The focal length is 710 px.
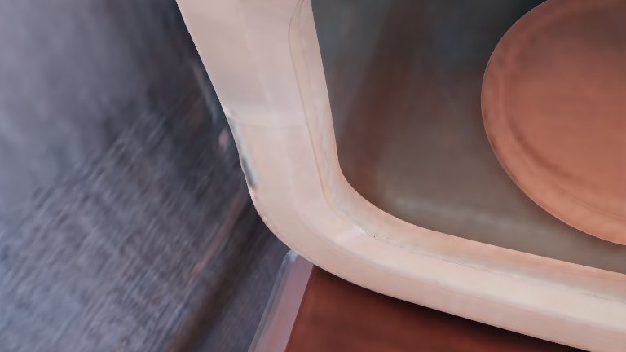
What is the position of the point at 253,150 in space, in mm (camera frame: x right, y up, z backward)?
(-13, 6, -155)

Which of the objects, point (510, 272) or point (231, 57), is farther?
point (510, 272)

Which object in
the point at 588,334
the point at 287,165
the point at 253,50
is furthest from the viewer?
the point at 588,334

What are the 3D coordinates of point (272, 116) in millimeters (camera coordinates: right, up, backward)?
(-8, 12, -140)

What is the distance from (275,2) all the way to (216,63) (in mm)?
22

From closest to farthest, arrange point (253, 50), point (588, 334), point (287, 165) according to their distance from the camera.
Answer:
1. point (253, 50)
2. point (287, 165)
3. point (588, 334)

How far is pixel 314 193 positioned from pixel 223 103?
1.37 inches

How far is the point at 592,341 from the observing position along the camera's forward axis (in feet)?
0.588

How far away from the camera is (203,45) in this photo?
0.127 m

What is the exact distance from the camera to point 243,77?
0.132 meters

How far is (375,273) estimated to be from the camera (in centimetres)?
18.9

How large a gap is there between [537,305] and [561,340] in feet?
0.060

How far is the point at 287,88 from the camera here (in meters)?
0.133

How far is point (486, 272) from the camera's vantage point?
0.568 ft

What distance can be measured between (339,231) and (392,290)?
2.8 cm

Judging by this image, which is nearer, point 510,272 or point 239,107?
point 239,107

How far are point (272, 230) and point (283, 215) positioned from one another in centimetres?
1.2

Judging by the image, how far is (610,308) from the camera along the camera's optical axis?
0.547ft

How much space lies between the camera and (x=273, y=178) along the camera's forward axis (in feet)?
0.535

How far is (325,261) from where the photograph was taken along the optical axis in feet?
0.637

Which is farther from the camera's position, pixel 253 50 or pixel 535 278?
pixel 535 278

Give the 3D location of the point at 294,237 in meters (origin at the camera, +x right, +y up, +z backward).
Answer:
(-0.005, -0.016, -0.187)

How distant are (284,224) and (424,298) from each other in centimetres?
4.4
